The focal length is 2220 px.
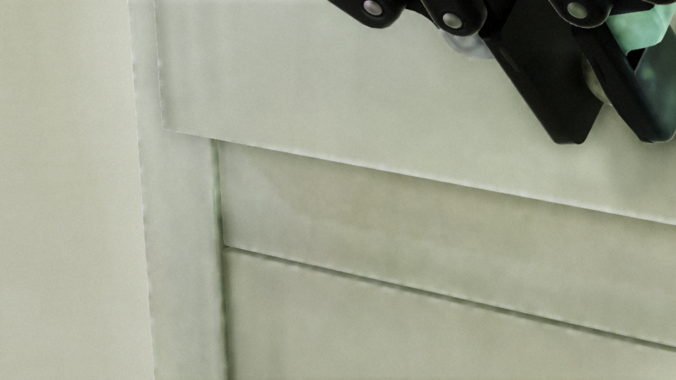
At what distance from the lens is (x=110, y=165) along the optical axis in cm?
107.1

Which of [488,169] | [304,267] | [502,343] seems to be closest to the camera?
[488,169]

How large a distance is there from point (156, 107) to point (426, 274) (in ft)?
0.318

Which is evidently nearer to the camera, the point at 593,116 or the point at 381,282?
the point at 593,116

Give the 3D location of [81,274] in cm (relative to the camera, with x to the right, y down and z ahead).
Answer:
(-12.8, 4.2, 110.6)

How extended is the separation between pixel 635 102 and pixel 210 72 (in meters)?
0.147

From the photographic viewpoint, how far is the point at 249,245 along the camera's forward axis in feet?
2.006

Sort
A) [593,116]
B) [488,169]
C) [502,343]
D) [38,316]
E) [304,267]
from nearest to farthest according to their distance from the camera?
[593,116] < [488,169] < [502,343] < [304,267] < [38,316]

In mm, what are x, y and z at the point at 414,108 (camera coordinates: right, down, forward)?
(19, -20, 536)

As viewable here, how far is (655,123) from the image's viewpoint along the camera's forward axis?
469 millimetres

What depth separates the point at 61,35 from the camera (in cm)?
106.9

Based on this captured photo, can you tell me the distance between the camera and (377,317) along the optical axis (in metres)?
0.588

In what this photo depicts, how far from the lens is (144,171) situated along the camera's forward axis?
24.72 inches

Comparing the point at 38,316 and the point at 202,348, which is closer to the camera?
the point at 202,348

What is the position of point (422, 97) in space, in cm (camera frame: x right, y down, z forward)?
(2.0, -2.2, 53.3)

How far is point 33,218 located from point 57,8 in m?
0.116

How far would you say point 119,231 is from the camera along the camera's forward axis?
1.079 meters

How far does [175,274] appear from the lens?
63.1cm

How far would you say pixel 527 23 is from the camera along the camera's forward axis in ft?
1.554

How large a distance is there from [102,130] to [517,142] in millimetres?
571

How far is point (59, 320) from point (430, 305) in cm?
57.8

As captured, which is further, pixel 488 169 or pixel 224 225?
pixel 224 225

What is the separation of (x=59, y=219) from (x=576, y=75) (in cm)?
64.9
